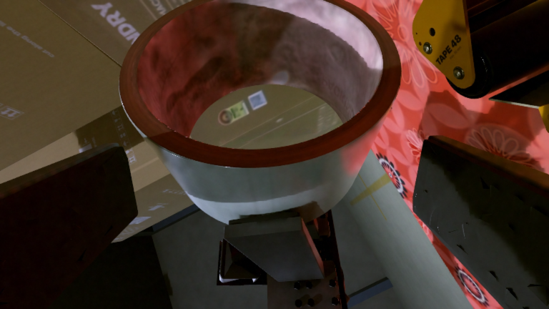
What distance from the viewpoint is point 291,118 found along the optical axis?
1162 millimetres

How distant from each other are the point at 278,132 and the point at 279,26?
1144mm

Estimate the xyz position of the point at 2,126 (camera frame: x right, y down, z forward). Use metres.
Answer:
(-0.708, -0.072, 0.663)

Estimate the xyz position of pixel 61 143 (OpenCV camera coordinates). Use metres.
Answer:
(-1.005, -0.052, 1.204)

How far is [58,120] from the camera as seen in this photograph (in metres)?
0.721

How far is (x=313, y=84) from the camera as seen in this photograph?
131mm

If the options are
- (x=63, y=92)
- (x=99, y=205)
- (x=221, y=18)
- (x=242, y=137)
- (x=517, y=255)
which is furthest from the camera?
(x=242, y=137)

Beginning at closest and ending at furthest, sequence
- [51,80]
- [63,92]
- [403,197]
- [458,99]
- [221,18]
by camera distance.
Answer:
[221,18]
[458,99]
[403,197]
[51,80]
[63,92]

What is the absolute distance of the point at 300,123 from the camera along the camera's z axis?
128.6 cm

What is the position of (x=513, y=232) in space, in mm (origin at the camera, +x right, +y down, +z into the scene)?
(43, 14, 45)

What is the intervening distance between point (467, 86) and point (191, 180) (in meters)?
0.154

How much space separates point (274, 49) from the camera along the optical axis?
123 mm

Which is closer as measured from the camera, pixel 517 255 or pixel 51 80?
pixel 517 255

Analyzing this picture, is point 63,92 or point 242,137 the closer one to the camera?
point 63,92

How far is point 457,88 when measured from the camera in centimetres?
15.4

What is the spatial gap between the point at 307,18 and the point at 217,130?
3.304ft

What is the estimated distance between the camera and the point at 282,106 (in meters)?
1.066

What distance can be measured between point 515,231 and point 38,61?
79.8 centimetres

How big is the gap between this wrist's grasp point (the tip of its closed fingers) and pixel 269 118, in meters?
0.995

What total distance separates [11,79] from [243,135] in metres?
0.691

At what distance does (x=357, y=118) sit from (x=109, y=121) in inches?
54.57

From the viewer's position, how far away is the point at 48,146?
3.969 feet

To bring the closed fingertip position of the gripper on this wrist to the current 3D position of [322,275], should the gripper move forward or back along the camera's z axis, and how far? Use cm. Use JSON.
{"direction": "forward", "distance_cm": 4.8}

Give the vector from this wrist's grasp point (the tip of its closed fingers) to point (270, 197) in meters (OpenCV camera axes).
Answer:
(0.000, 0.004, -0.009)

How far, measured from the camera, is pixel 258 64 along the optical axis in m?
0.130

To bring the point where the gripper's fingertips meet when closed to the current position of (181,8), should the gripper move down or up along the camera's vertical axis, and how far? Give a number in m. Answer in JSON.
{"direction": "up", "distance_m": 0.064}

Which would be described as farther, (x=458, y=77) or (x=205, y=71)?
(x=458, y=77)
